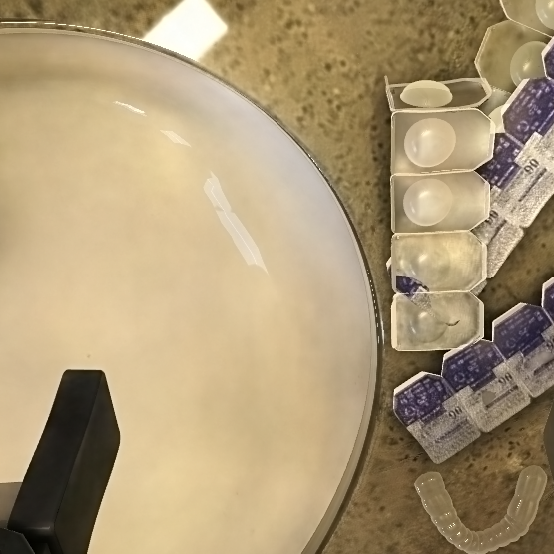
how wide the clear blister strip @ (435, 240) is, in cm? My estimate is 4.5 centimetres.
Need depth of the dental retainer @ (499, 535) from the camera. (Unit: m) It's 0.395 metres away.
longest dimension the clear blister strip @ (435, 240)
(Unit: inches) 5.0 inches, roughly.
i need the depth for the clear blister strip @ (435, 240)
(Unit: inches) That's 13.9 inches.
